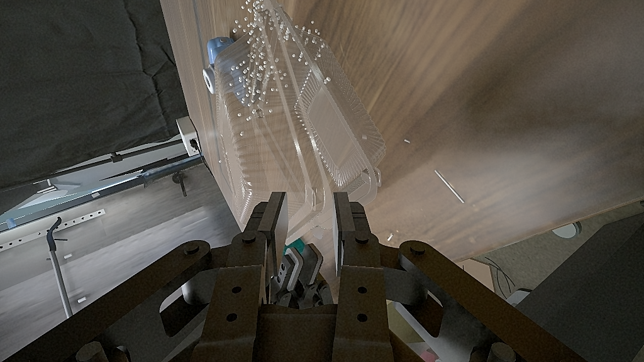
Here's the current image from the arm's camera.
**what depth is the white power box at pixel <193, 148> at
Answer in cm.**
109.9 centimetres

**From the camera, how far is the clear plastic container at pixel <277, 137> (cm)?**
17.0 centimetres

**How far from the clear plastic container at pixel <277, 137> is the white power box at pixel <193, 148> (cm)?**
102.8 centimetres

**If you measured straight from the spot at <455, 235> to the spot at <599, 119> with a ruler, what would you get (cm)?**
9.6 centimetres

